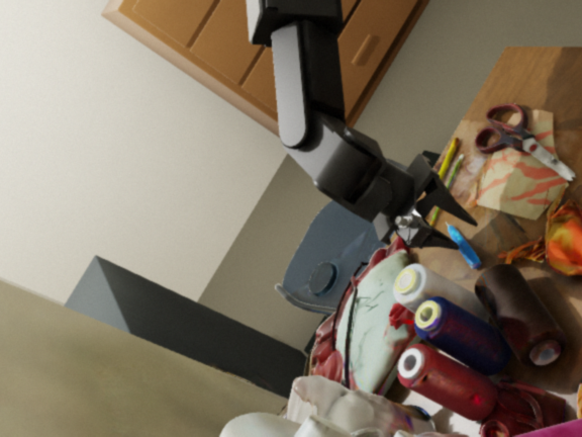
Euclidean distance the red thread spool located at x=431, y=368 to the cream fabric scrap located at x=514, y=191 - 27.8 cm
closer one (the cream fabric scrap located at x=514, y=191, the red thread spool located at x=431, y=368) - The red thread spool
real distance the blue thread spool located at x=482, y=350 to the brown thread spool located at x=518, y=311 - 5.4 cm
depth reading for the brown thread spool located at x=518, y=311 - 60.4 cm
